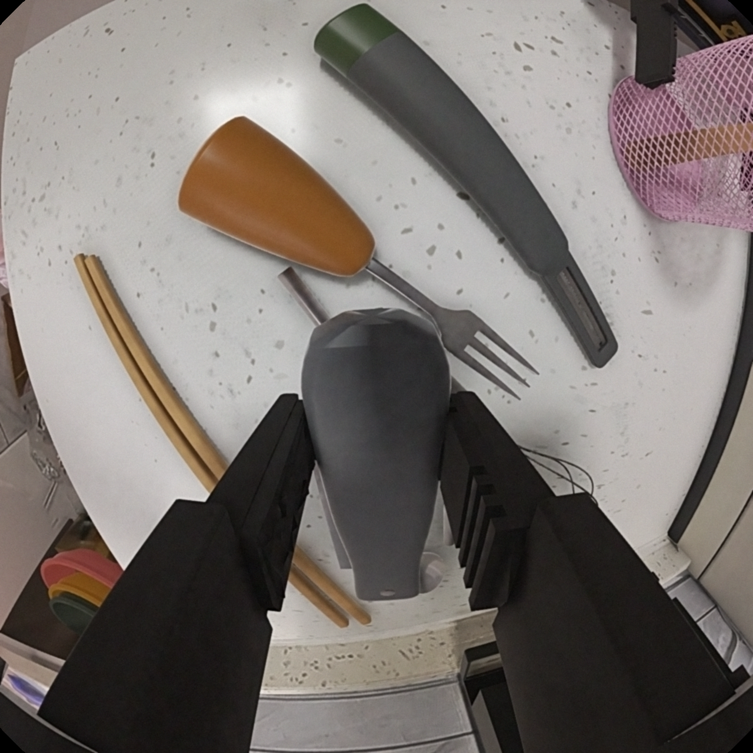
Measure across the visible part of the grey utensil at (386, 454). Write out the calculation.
True size ~ 2.3 cm
Opposite edges: (314, 454), (440, 454)
Size in the image = 440 - 314 = 126 px
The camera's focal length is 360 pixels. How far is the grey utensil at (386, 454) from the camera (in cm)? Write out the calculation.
Depth = focal length * true size / size in the image = 360 * 2.3 / 126 = 6.6 cm
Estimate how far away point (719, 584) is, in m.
0.15
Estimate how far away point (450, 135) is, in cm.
9.0
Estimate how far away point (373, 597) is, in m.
0.10
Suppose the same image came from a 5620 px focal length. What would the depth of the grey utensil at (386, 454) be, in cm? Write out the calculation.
Depth = focal length * true size / size in the image = 5620 * 2.3 / 126 = 102.6 cm
